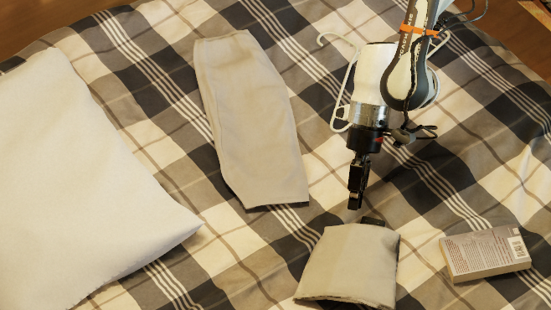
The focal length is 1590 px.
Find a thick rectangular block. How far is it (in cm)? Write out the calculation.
Location: (468, 264)
Edge pixels: (444, 261), (524, 245)
Size in the image = √((524 − 444)² + (261 − 245)²) = 82 px
Physical size ≈ 17.4 cm
Distance from the camera = focal length × physical size / size in the image = 1590 × 17.4 / 82 = 337.4 cm
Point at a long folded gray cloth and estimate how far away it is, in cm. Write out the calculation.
Location: (245, 110)
Edge pixels: (211, 131), (292, 111)
Size in the image = √((292 − 211)² + (131 − 111)²) = 83 px
Physical size ≈ 19.4 cm
Distance from the camera = focal length × physical size / size in the image = 1590 × 19.4 / 83 = 371.6 cm
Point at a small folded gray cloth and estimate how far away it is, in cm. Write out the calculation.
Location: (345, 277)
Edge pixels: (308, 260), (396, 270)
Size in the image = √((396 − 308)² + (270 − 260)²) = 89 px
Physical size ≈ 18.7 cm
Distance from the camera = focal length × physical size / size in the image = 1590 × 18.7 / 89 = 334.1 cm
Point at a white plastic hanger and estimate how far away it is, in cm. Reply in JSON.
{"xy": [353, 59], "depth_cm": 371.8}
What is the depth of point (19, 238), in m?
3.27
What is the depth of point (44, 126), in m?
3.48
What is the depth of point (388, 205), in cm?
345.9
